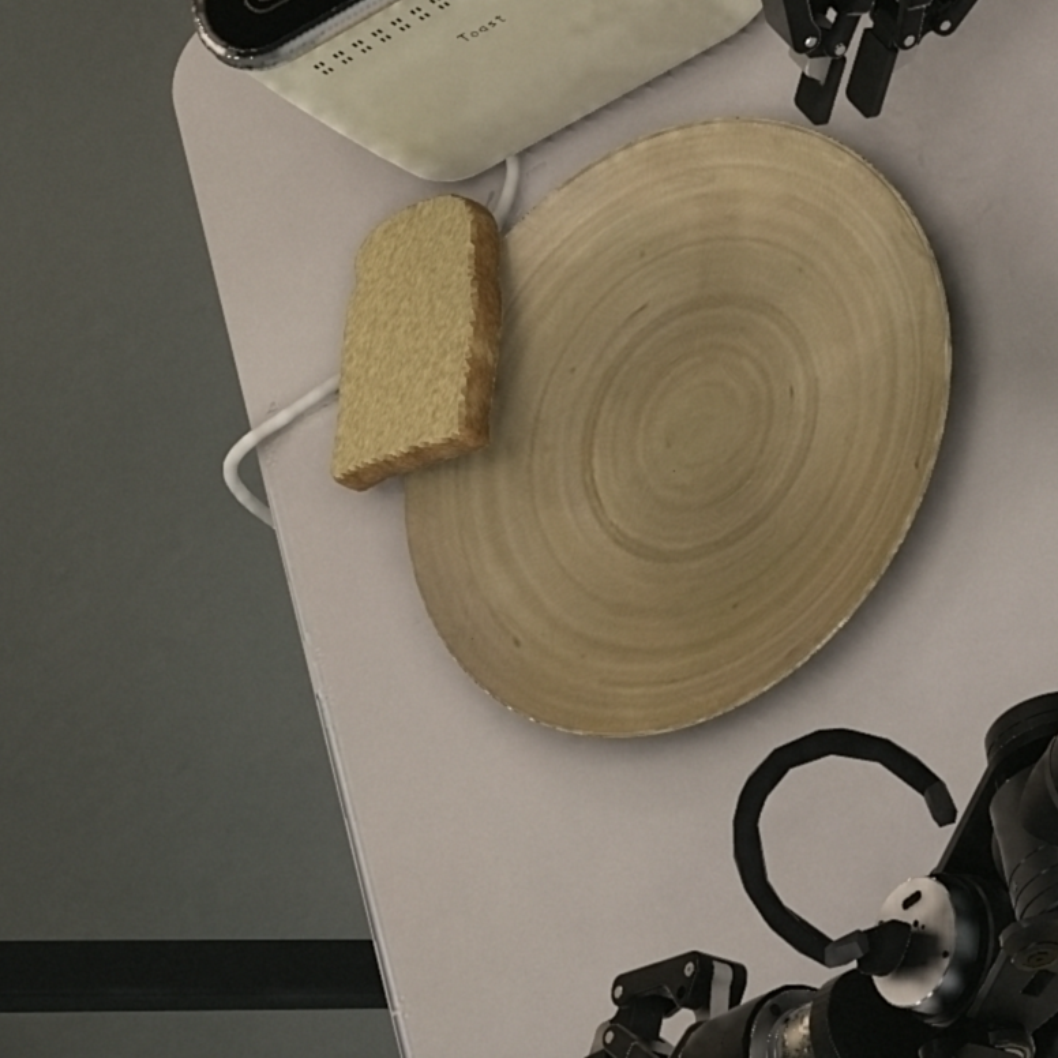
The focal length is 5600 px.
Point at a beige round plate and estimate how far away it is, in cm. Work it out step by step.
Position in the image: (766, 277)
Edge pixels: (563, 730), (811, 128)
Span in pixels = sqrt((811 - 563)^2 + (730 - 128)^2) = 651 px
Real span: about 30.3 cm
Distance from the camera = focal length * real span / span in pixels = 5600 * 30.3 / 651 = 260.6 cm
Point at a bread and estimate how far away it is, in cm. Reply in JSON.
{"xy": [426, 318], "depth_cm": 267.9}
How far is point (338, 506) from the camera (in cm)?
273.1
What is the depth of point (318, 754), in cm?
366.3
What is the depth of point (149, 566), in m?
3.805
